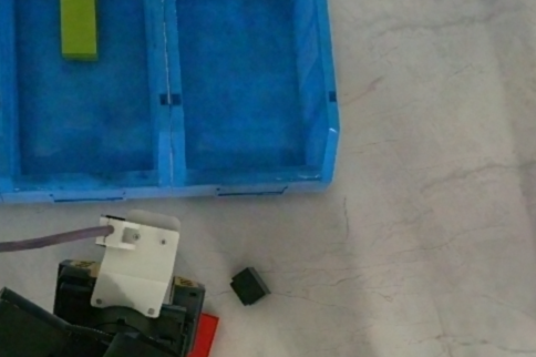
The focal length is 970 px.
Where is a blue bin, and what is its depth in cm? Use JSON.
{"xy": [280, 85], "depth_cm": 99.3}
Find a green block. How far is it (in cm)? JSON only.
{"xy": [71, 26], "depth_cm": 92.3}
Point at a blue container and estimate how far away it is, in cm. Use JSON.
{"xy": [48, 152], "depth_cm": 93.4}
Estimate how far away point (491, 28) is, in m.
1.056
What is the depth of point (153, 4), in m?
0.867
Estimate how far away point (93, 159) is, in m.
0.941
